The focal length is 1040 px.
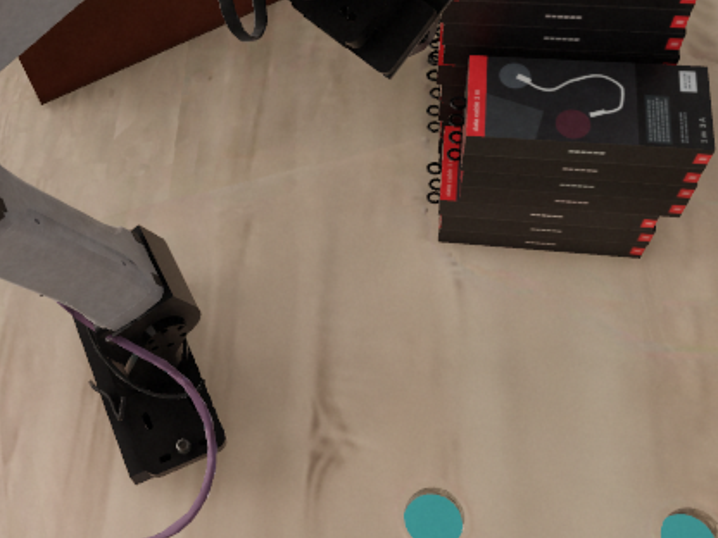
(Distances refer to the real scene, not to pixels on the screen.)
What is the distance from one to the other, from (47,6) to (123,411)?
0.45 meters

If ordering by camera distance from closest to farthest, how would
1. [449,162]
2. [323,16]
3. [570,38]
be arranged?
[323,16] < [570,38] < [449,162]

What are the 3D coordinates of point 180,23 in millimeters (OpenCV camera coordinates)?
(-183, -253, 1049)

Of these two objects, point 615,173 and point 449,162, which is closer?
point 615,173

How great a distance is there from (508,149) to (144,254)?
0.29m

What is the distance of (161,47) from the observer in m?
1.06

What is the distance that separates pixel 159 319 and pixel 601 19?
39.9 cm

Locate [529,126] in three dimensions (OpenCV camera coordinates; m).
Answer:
(0.128, -0.108, 0.799)

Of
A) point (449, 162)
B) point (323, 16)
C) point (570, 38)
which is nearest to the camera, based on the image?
point (323, 16)

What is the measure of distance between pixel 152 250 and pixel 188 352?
0.15m

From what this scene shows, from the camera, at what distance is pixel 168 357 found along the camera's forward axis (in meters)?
0.80

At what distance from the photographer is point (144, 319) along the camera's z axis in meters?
0.74

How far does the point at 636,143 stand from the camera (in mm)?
792

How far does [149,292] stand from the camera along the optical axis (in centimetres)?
72.4

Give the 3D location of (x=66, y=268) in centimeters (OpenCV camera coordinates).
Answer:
(-18.8, 0.0, 65.6)

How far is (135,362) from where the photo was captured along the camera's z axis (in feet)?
2.55

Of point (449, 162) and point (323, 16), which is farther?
point (449, 162)

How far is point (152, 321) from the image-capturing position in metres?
0.75

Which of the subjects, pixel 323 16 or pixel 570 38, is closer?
pixel 323 16

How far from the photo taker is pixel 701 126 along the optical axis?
0.80 metres

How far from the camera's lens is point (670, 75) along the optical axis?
0.82m

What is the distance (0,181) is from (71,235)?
0.07 m
